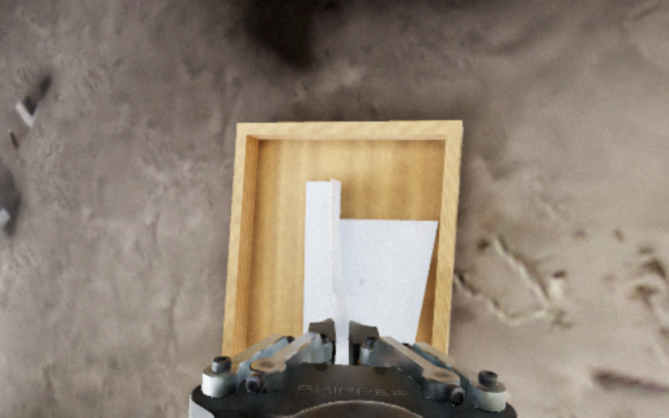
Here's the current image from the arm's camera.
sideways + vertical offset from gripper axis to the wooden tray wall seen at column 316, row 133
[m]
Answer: Left: 0.014 m / up: 0.114 m.
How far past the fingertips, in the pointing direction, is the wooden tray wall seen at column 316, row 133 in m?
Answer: Roughly 0.027 m.
